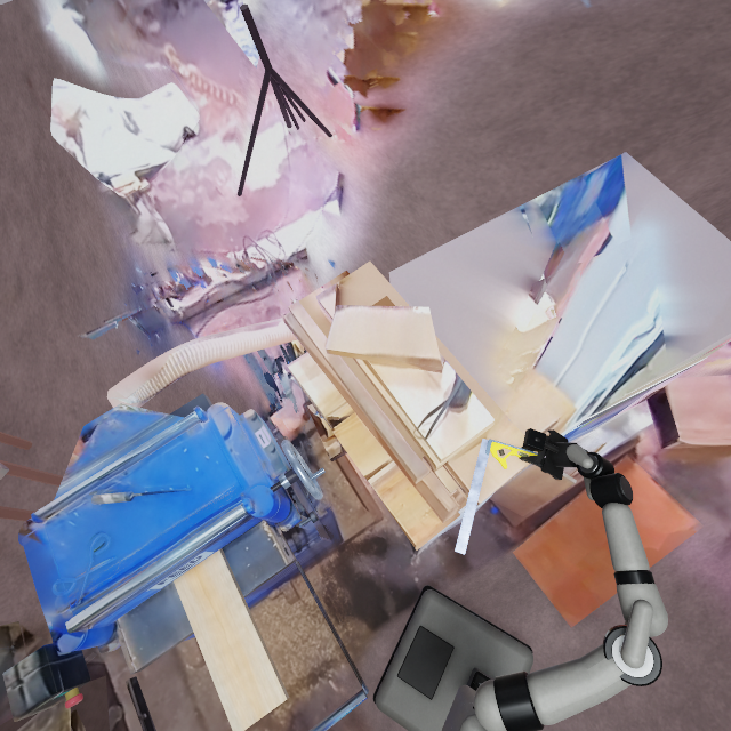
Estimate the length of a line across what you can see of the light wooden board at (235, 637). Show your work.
Physical size: about 16.5 cm
Opposite edges: (202, 653), (257, 628)
Size in pixels = sqrt((257 - 202)^2 + (653 - 628)^2) = 60 px
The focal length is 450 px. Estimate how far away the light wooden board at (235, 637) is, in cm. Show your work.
Distance from the camera = focal length * physical size / size in pixels = 450 * 16.5 / 60 = 123.8 cm
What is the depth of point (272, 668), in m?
1.227
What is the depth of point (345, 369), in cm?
132.3
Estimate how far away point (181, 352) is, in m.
1.581
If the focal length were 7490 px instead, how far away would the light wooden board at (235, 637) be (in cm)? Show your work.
Distance from the camera = focal length * physical size / size in pixels = 7490 * 16.5 / 60 = 2059.8 cm
